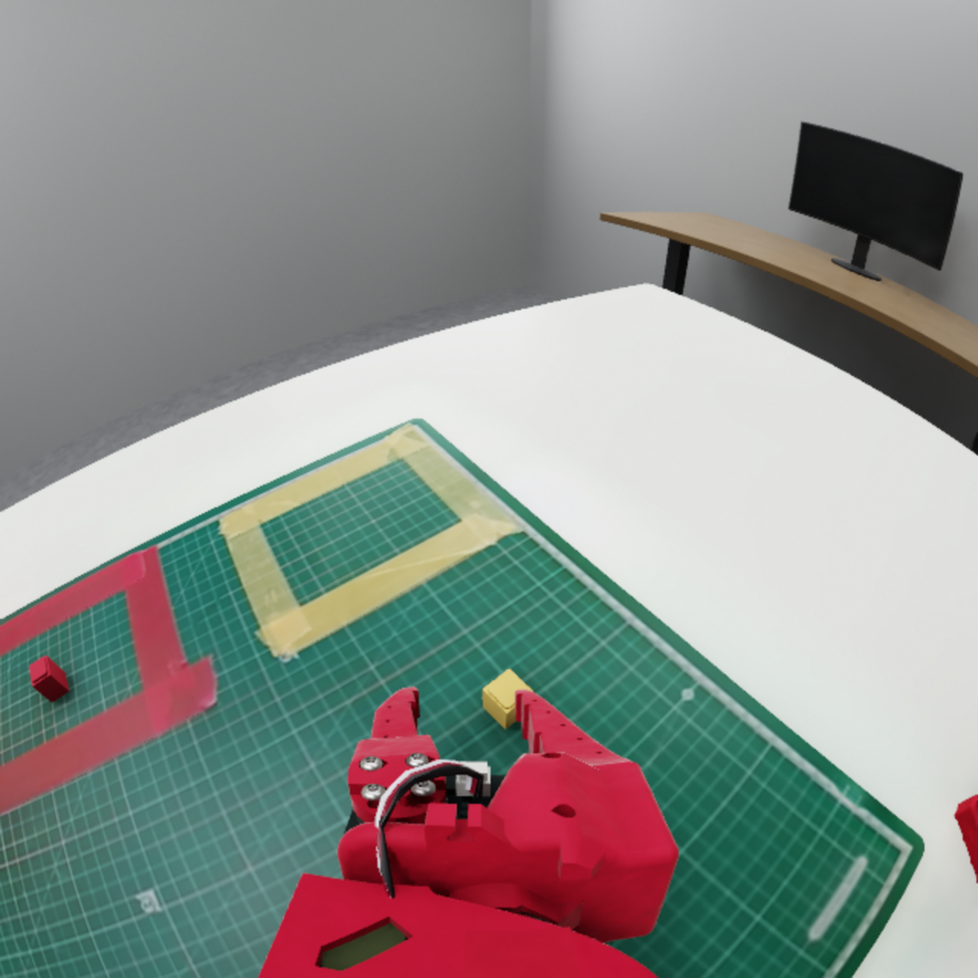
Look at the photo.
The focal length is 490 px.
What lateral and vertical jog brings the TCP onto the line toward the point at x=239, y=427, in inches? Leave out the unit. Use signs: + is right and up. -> -8.6, +4.5
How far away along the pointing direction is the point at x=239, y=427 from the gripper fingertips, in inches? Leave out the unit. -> 9.2
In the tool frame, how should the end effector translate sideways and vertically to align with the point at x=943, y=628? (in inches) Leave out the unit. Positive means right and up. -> +12.5, -0.9
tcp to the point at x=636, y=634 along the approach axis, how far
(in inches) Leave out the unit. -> 2.7
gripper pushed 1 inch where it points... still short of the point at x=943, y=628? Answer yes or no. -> Yes
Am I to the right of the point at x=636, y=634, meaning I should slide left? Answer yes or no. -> No
